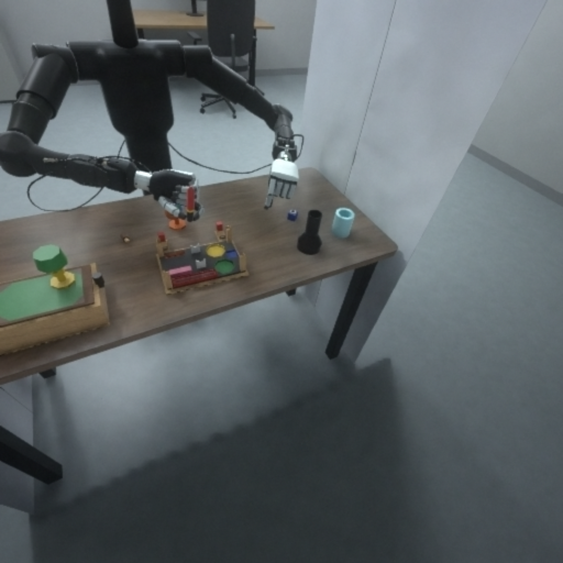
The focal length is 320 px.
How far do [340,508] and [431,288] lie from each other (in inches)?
54.11

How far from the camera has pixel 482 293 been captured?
2065 millimetres

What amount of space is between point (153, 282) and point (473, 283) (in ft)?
6.64

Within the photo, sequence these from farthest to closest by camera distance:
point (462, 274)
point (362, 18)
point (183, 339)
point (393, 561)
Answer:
1. point (462, 274)
2. point (183, 339)
3. point (393, 561)
4. point (362, 18)

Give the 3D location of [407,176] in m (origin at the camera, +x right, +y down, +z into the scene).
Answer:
(0.393, -0.328, 1.008)

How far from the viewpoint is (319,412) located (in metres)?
1.45

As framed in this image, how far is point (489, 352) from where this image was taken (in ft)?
5.77

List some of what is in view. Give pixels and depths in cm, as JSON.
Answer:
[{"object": "shade", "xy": [56, 256], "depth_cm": 70.9}, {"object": "light blue hollow cylinder", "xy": [342, 225], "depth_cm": 107.7}, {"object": "blotter", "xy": [14, 300], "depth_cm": 73.0}, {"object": "black flared cylinder", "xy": [311, 238], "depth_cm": 101.0}]

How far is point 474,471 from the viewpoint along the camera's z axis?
52.89 inches

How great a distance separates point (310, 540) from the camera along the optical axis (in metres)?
1.14

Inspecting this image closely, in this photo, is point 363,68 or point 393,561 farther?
point 393,561

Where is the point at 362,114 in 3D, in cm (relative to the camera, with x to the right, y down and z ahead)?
(27.5, -56.7, 110.1)

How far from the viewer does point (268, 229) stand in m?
1.11

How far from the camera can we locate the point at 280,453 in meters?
1.32

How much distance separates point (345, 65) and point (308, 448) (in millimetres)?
1457

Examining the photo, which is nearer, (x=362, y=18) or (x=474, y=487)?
(x=362, y=18)

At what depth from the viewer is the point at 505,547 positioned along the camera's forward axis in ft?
3.87

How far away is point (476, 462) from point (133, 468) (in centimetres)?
140.0
